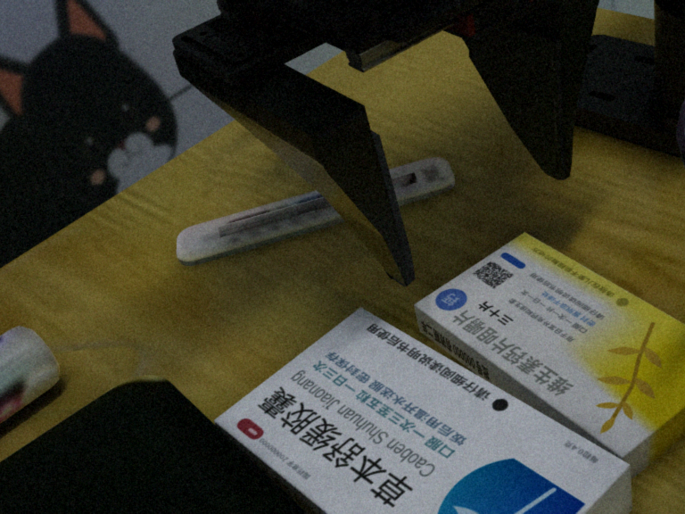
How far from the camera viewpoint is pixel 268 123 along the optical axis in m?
0.335

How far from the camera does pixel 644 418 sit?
32.7cm

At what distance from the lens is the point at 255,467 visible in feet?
1.083

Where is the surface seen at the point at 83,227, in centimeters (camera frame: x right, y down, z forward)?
(-13.6, -1.5, 52.3)

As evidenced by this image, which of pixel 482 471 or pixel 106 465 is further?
pixel 106 465

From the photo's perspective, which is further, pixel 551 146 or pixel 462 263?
pixel 462 263

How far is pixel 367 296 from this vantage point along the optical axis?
0.431m

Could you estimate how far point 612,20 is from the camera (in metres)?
0.580

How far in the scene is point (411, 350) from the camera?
0.365m

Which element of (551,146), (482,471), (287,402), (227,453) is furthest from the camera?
(551,146)

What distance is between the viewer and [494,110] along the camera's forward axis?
1.736ft

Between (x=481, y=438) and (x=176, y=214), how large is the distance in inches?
9.65

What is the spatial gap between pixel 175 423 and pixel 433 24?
0.165 m

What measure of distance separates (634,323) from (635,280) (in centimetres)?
4.4

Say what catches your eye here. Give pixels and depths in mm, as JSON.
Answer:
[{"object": "white thermometer", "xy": [280, 226], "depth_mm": 481}]

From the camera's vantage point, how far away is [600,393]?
0.339 meters

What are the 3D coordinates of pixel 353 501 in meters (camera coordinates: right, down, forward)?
(0.004, 0.079, 0.317)

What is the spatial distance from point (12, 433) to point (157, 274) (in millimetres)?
103
